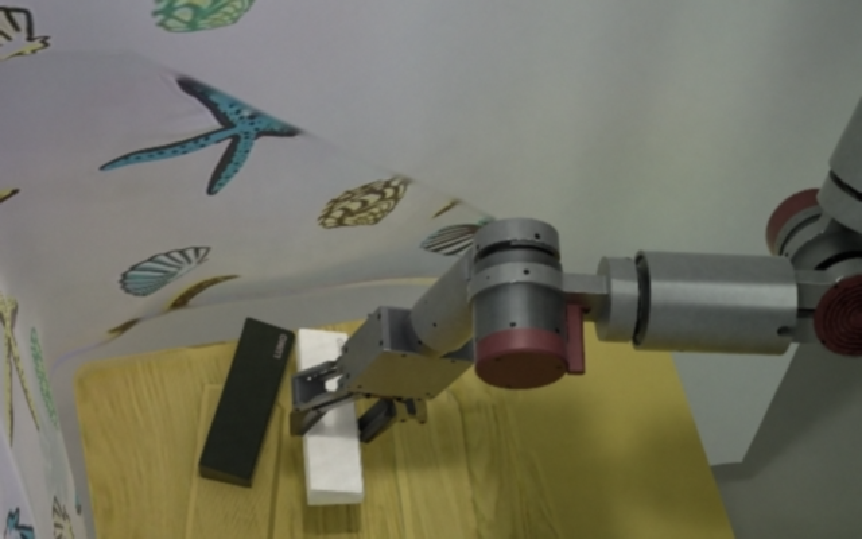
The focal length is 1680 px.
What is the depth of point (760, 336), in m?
1.185
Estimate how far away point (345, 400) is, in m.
1.401
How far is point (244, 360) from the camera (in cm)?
160.4
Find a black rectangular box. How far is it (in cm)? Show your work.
Location: (255, 413)
Endpoints: (222, 482), (273, 326)
Apparent span = sqrt((273 - 222)^2 + (482 - 326)^2) = 164 px
Physical span: about 16.1 cm
Depth = focal length * physical span / apparent span = 1680 * 16.1 / 164 = 164.9 cm
